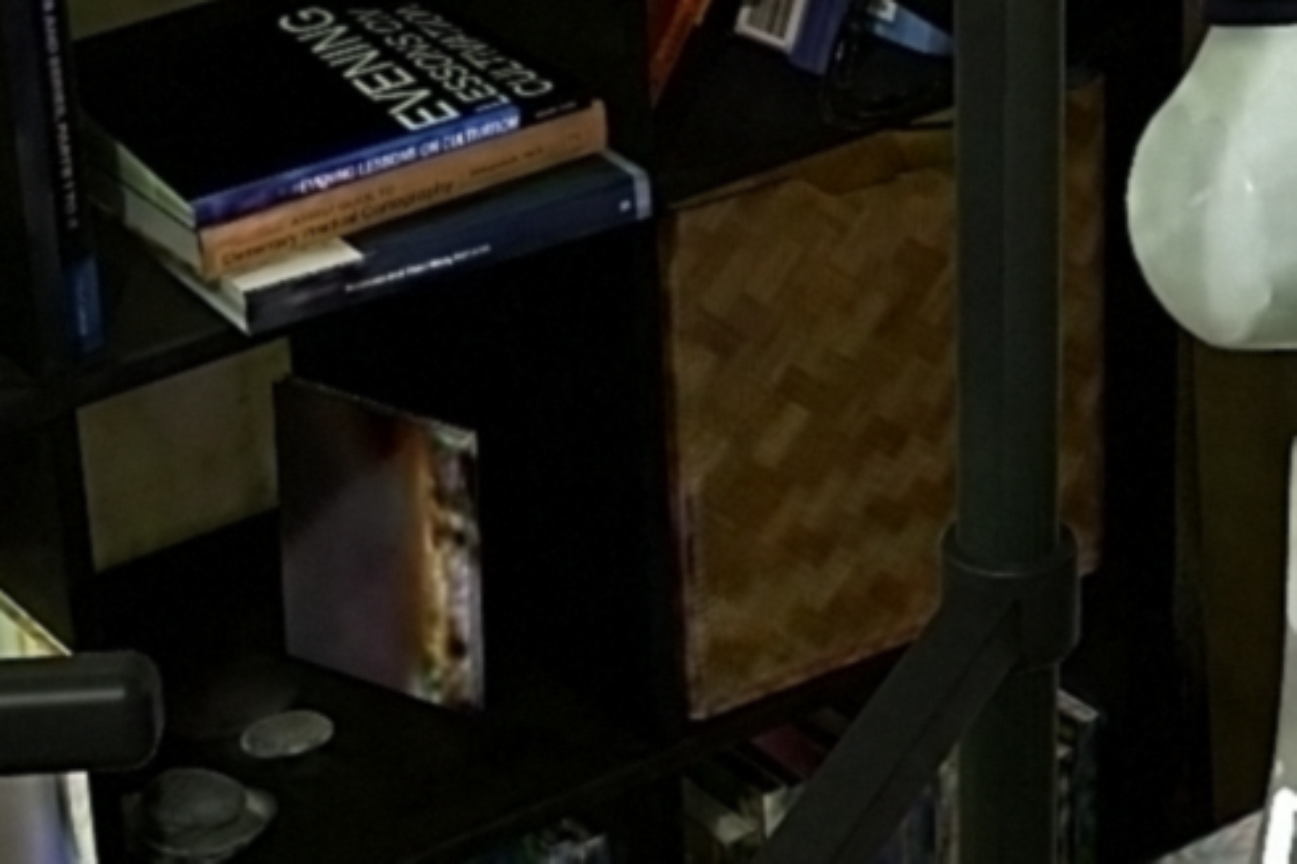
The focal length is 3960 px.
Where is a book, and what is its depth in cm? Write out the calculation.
Pixel: (207, 93)
Edges: (92, 160), (509, 41)
Span in pixels = √((509 − 92)² + (160 − 41)²) = 434 px
True span ≈ 23.8 cm
Distance from the camera = focal length × true span ÷ span in pixels = 3960 × 23.8 ÷ 434 = 217.2 cm
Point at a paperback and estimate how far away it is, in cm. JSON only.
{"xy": [418, 622], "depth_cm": 228.1}
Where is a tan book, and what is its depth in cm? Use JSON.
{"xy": [299, 217], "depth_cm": 197.6}
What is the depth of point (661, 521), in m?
2.176
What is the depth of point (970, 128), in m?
1.280
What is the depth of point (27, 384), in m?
1.925
